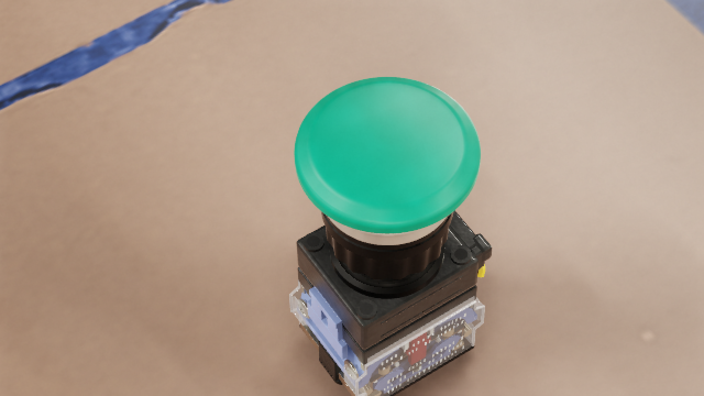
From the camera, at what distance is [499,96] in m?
0.484

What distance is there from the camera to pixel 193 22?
506 mm

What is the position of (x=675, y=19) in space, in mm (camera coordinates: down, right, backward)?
(-49, 88, -498)

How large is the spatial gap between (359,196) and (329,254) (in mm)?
43

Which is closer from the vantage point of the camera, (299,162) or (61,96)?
(299,162)

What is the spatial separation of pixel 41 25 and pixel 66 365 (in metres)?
0.113

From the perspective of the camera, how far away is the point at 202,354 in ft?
1.441

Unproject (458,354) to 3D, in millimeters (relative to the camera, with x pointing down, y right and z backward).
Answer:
(37, 25, -433)

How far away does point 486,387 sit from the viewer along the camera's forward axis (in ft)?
1.410

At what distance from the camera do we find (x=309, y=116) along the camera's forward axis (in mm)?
379

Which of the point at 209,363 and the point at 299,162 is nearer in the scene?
the point at 299,162

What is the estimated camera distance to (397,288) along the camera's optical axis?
0.397 meters

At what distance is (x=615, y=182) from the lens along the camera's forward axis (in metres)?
0.465

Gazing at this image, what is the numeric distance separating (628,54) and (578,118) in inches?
1.04

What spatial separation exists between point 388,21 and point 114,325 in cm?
11.9

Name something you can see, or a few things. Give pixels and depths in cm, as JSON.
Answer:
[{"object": "green button", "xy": [384, 327], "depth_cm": 40.0}]

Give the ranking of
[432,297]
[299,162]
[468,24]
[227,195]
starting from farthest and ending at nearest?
[468,24], [227,195], [432,297], [299,162]

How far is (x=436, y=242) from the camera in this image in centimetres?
38.5
